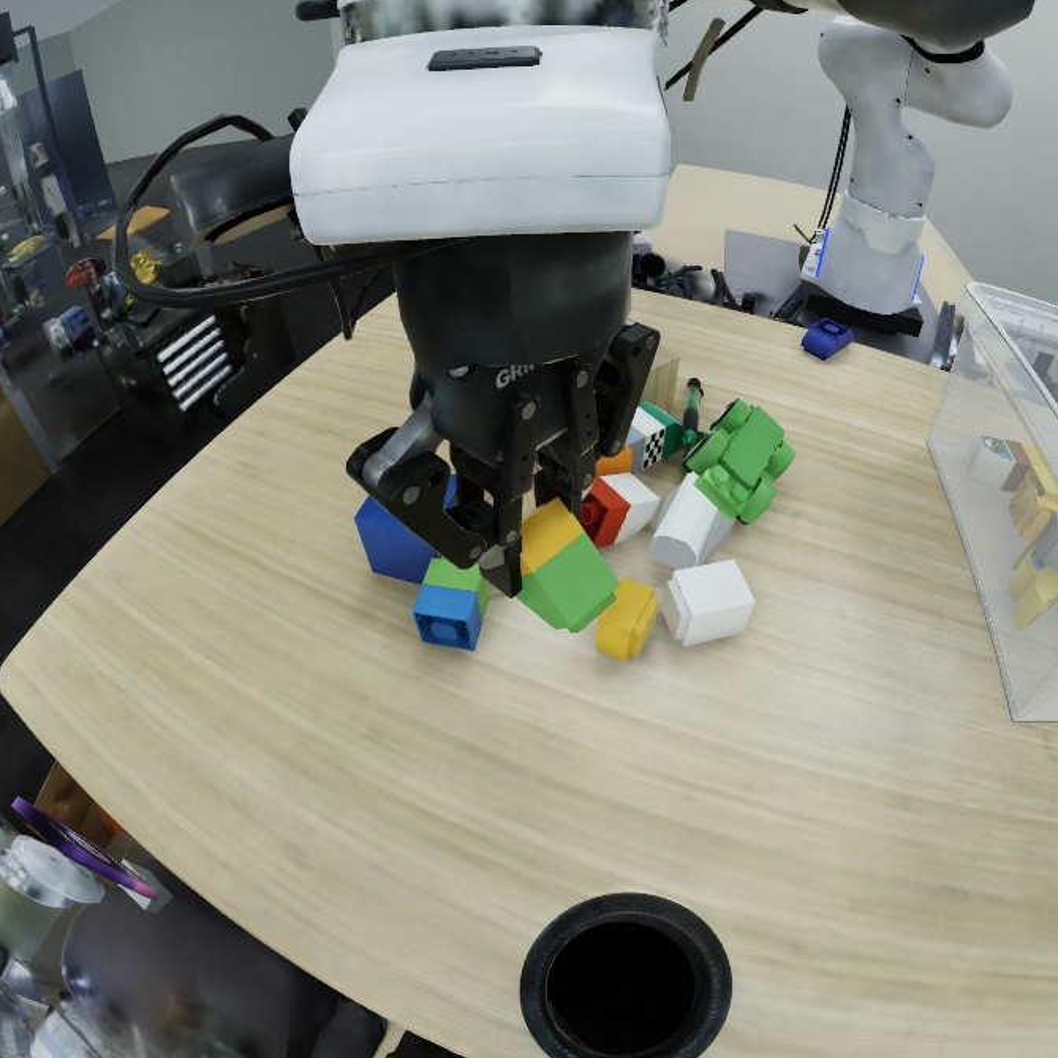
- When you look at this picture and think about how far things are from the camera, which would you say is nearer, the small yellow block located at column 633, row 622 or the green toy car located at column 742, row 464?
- From the camera's viewpoint, the closer of the small yellow block located at column 633, row 622 and the green toy car located at column 742, row 464 is the small yellow block.
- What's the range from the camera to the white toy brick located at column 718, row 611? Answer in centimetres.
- From where the picture was taken, the white toy brick located at column 718, row 611 is about 32.3 cm away.
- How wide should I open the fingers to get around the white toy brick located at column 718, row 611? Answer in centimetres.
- To grasp the white toy brick located at column 718, row 611, the gripper must open about 5.3 cm.
